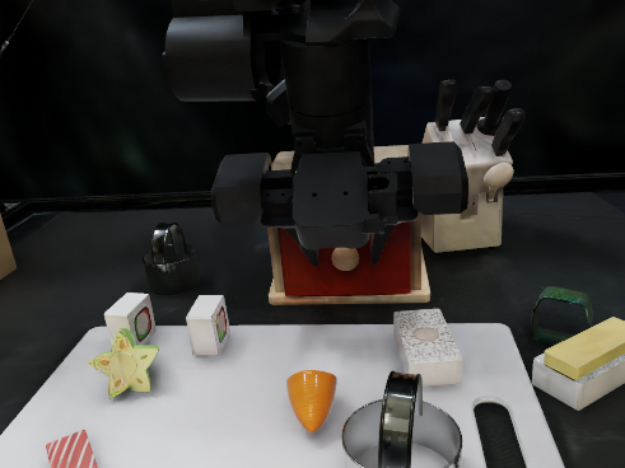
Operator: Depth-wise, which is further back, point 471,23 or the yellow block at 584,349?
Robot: point 471,23
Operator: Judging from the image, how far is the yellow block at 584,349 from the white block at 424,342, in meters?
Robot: about 0.104 meters
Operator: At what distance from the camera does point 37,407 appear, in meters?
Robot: about 0.410 meters
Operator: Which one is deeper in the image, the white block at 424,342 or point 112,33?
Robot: point 112,33
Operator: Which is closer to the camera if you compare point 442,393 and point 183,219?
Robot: point 442,393
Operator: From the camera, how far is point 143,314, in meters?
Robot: about 0.472 meters
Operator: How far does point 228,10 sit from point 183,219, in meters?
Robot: about 0.443 meters
